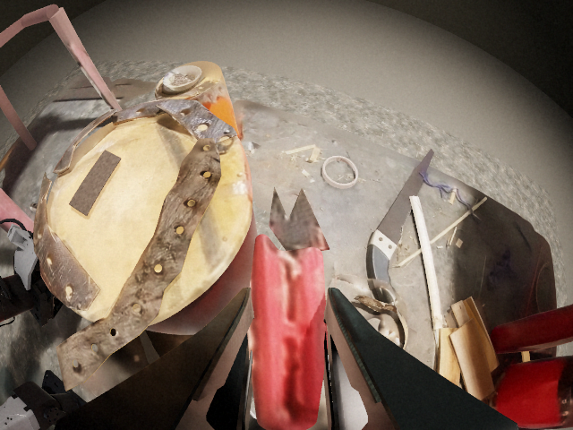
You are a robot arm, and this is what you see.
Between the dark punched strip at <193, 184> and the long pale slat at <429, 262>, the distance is 525 mm.
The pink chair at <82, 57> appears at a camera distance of 382 mm.
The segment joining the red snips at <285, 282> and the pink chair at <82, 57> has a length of 685 mm.
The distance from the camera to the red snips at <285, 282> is 96 mm.
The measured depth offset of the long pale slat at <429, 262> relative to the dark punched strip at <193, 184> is 336 mm.
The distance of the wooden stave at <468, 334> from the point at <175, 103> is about 644 mm.
